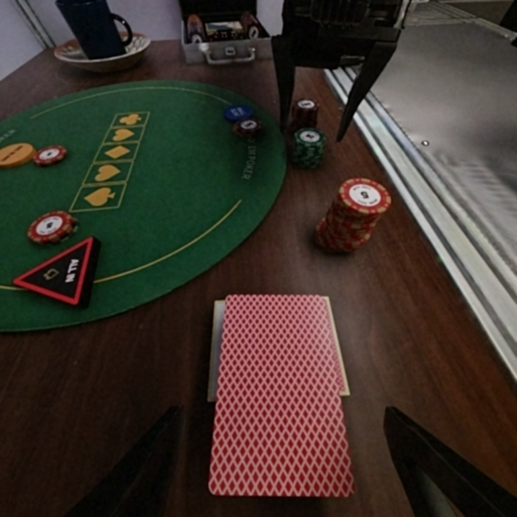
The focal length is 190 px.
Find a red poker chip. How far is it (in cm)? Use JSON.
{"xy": [54, 230], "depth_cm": 19.4}
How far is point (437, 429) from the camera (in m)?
0.128
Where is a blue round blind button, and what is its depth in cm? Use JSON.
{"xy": [244, 110], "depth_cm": 31.9}
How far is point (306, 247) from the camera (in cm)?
19.9
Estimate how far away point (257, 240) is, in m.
0.202
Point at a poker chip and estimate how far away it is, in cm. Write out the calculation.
Pixel: (248, 127)
Opposite edges: (235, 125), (261, 125)
Size in pixels = 261 - 235 = 26 px
True size: about 4.0 cm
Depth = focal length * true size / size in pixels = 190 * 4.0 / 26 = 29.2 cm
